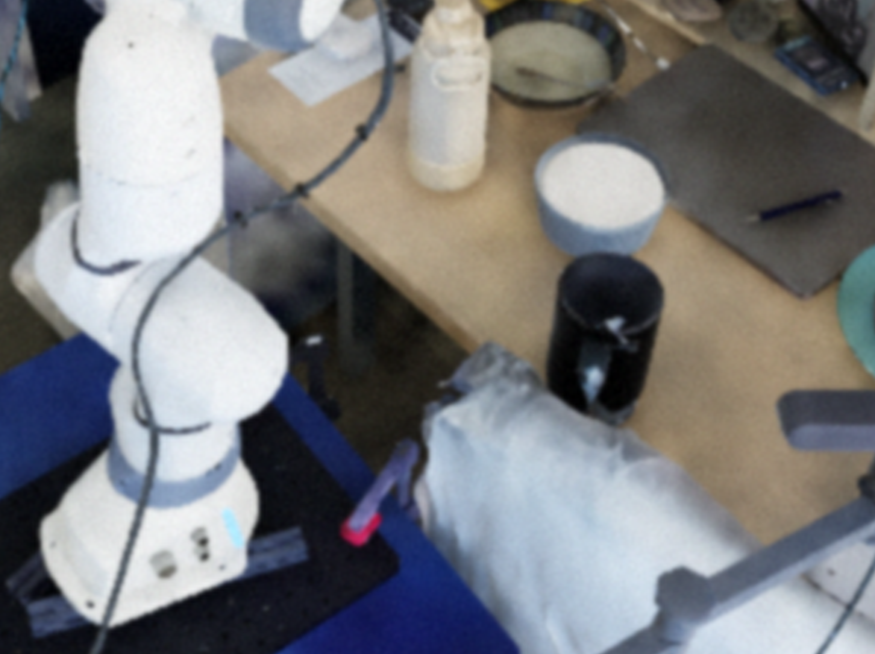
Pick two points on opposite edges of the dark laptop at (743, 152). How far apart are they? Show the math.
True size ≈ 35.0 cm
Opposite edges: (646, 82), (873, 246)
Size in the image = √((873 − 646)² + (246 − 82)²) = 280 px
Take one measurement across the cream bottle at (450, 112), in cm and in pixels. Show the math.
True size ≈ 8.8 cm
Opposite edges: (411, 110), (486, 114)
Size in the image = √((486 − 411)² + (114 − 110)²) = 75 px
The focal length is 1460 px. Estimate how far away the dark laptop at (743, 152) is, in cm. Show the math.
Distance from the camera = focal length × true size / size in the image = 1460 × 35.0 / 280 = 182.5 cm
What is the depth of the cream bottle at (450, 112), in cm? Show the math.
Distance from the camera = focal length × true size / size in the image = 1460 × 8.8 / 75 = 171.3 cm
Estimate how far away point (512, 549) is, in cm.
140.0
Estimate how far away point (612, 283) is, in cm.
150.3
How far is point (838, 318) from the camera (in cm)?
159.6
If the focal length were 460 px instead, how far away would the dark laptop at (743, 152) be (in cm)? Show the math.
Distance from the camera = focal length × true size / size in the image = 460 × 35.0 / 280 = 57.5 cm
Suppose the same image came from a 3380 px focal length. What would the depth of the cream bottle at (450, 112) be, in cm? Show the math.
Distance from the camera = focal length × true size / size in the image = 3380 × 8.8 / 75 = 396.6 cm
